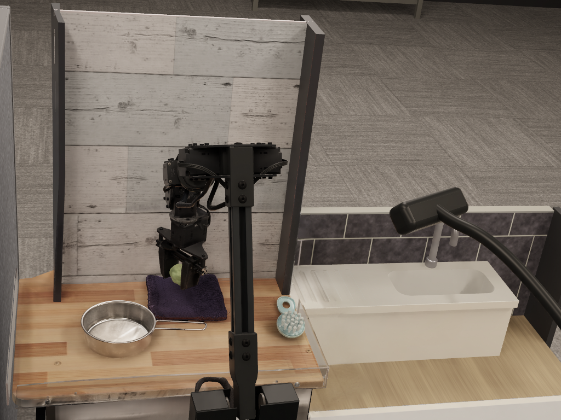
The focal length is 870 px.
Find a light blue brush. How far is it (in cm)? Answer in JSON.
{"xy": [291, 328], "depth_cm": 123.2}
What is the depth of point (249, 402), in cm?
88.0
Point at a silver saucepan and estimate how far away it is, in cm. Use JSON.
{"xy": [135, 329], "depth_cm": 120.7}
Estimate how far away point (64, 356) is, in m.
1.142
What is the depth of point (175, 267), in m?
1.229
